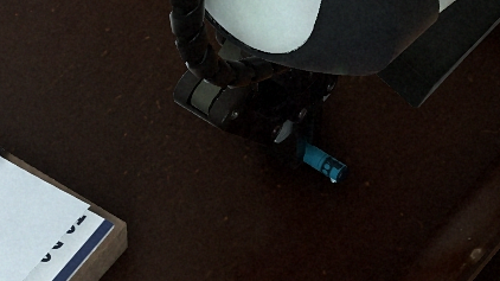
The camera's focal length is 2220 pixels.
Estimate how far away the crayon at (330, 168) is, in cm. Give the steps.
True size ≈ 2.1 cm
Edges: (305, 152), (345, 177)
Size in pixels = √((345 − 305)² + (177 − 152)²) = 47 px
Distance from the camera = focal length × true size ÷ size in pixels = 2220 × 2.1 ÷ 47 = 99.2 cm
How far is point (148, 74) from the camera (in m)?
1.03
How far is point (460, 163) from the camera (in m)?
0.99
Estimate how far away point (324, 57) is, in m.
0.68
